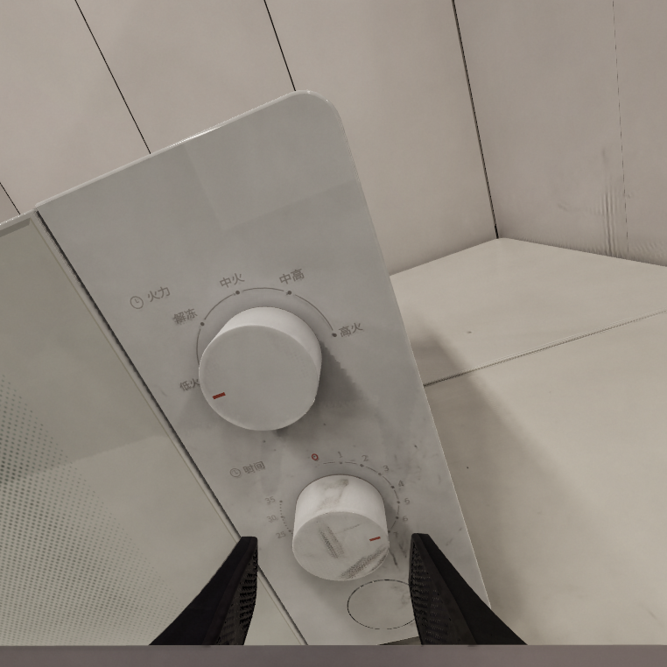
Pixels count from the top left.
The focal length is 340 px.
Q1. How far is point (543, 604) from me, looking through this camera? Tell me briefly.
A1. 183 millimeters.

Q2. How far is point (200, 198) from me, looking through this camera? Tell me briefly.
A2. 101 millimeters.

Q3. How far is point (569, 43) from me, looking through this camera? Tell me briefly.
A3. 505 millimeters.

Q4. How far is point (249, 312) from me, looking through this camera? Tell me briefly.
A4. 109 millimeters.

Q5. How far is point (415, 70) from me, looking through this camera? Tell me briefly.
A5. 802 millimeters.

Q6. How far is point (408, 295) from me, looking through this camera? Tell me briefly.
A6. 742 millimeters.

Q7. Checking: how far is point (97, 77) from my camera right now? Tell me briefly.
A7. I'd estimate 807 millimeters.

